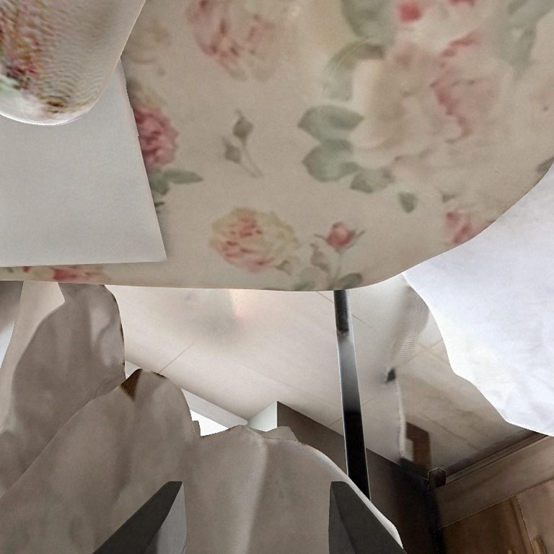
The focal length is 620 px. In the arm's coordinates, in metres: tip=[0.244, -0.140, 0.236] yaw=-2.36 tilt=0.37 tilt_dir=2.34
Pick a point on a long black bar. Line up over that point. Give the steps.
Long black bar: pixel (353, 456)
Where the gripper would land: (271, 12)
Error right in the picture ≈ 0.070 m
Error up in the picture ≈ -0.367 m
Picture right, in the arm's axes = (cos(yaw), sin(yaw)) = (cos(-2.36), sin(-2.36)) = (-0.710, -0.704)
Picture up, in the arm's axes = (-sin(yaw), cos(yaw)) = (0.704, -0.710)
Move = error right × picture right + error up × picture up = 0.070 × (-0.710, -0.704) + (-0.367) × (0.704, -0.710) = (-0.308, 0.211) m
New position = tip + move = (0.244, -0.140) + (-0.308, 0.211) = (-0.064, 0.071) m
Distance to move = √((-0.308)² + 0.211²) = 0.373 m
Lined up to begin with (within 0.02 m)? 0.373 ≥ 0.02, so no
